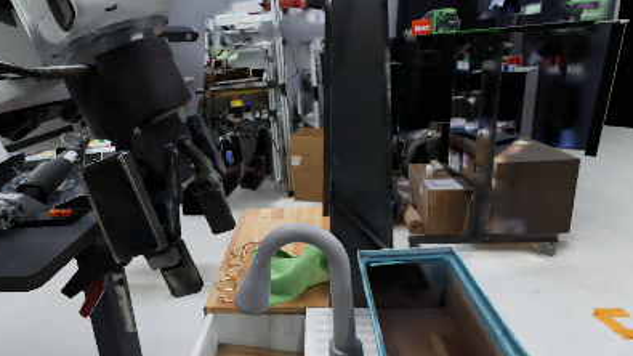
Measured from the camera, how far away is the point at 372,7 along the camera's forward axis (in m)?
0.492

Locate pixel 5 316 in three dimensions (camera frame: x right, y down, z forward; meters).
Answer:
(-1.292, 0.574, 1.461)

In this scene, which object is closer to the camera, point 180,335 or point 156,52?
point 156,52

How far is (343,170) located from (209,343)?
0.334 metres

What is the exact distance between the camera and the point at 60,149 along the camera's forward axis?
0.733 meters

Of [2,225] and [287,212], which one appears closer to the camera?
[2,225]

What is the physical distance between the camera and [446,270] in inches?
17.57

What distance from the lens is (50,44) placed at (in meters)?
0.205

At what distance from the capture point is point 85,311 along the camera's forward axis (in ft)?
2.037

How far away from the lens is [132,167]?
0.207 meters

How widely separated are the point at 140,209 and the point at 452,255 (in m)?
0.340

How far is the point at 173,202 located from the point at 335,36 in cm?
34.3

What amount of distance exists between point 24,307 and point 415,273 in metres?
1.785

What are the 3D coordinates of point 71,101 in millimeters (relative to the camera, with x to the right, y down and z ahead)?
(-199, -61, 287)

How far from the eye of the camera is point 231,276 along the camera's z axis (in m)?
0.701

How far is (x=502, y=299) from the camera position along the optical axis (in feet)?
5.270

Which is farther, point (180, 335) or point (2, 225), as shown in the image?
point (180, 335)
